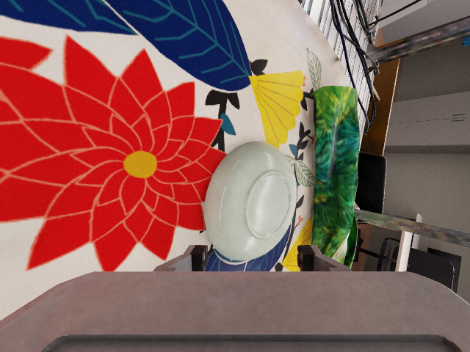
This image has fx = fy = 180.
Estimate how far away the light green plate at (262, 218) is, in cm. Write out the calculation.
Actual span: about 17.7 cm
Edges: (250, 141), (250, 259)
Span in pixels = 259 - 141 = 118 px
Depth = focal length * actual span / span in pixels = 180 * 17.7 / 118 = 27.0 cm
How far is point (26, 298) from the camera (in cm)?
14.4
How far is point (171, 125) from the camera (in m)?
0.203
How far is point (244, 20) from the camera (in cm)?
25.4
